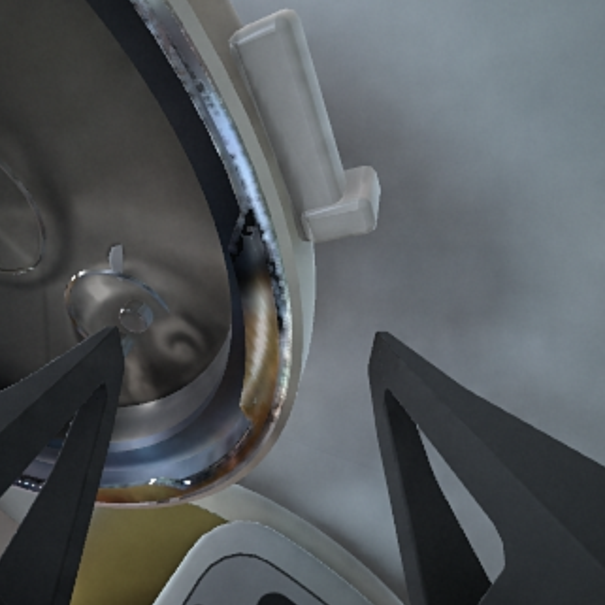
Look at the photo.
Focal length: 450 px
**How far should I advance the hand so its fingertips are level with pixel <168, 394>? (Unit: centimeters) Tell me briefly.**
Approximately 4.3 centimeters.

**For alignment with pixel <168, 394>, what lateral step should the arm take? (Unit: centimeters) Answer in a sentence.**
It's 3.5 centimeters to the left.

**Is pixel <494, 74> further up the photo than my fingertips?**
Yes.

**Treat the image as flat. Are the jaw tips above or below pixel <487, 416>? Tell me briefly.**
In the image, the jaw tips are above pixel <487, 416>.

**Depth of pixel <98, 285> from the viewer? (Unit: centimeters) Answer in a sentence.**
It's roughly 16.9 centimeters from the lens.

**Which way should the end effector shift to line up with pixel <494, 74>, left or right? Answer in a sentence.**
For pixel <494, 74>, it's right.

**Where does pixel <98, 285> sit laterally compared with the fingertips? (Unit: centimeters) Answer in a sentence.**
That's 5.7 centimeters to the left.

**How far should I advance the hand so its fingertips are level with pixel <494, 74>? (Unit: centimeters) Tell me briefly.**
3.8 centimeters along the approach axis.

